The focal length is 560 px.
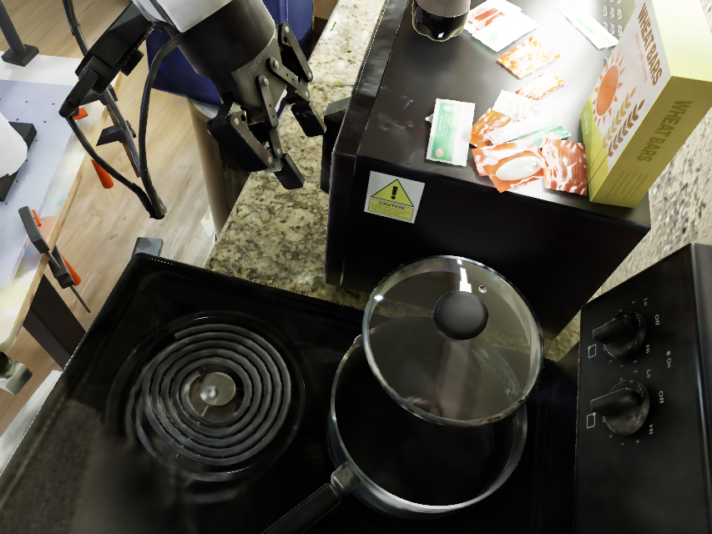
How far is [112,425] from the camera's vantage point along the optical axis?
0.64 meters

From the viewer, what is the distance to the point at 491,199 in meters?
0.58

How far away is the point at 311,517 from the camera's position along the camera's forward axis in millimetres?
521

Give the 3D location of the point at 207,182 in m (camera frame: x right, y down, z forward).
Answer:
(-0.412, -0.235, 1.552)

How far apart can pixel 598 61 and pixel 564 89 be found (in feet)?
0.27

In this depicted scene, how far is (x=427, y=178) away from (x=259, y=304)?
0.957 feet

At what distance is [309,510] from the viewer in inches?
20.63

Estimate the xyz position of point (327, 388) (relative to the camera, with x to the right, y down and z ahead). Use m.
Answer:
(-0.035, 0.148, 0.680)

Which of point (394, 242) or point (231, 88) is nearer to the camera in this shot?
point (231, 88)

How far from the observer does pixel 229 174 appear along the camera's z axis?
1.44 m

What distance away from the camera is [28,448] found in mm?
609

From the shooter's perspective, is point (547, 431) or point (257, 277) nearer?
point (547, 431)

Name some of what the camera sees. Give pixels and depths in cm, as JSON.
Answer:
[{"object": "sachet", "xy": [558, 153], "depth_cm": 60.0}, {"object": "glass pot lid", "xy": [422, 341], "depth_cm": 59.1}]

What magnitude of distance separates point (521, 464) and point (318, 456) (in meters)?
0.24

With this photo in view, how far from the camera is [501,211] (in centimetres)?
59.2

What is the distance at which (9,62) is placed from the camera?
117.4cm

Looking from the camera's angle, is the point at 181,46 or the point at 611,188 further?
the point at 611,188

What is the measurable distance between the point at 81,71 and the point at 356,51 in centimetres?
79.3
